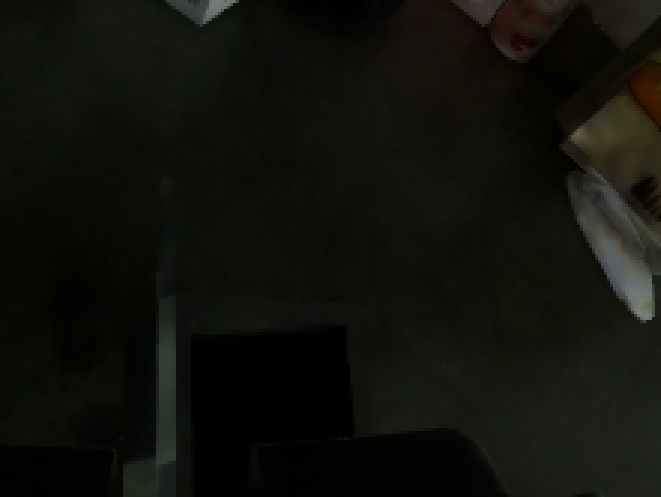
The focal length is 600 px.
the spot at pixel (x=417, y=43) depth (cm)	65
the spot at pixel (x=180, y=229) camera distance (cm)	40
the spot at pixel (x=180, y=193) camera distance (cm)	41
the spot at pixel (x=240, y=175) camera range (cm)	45
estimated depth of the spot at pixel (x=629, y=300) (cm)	61
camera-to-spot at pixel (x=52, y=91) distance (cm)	40
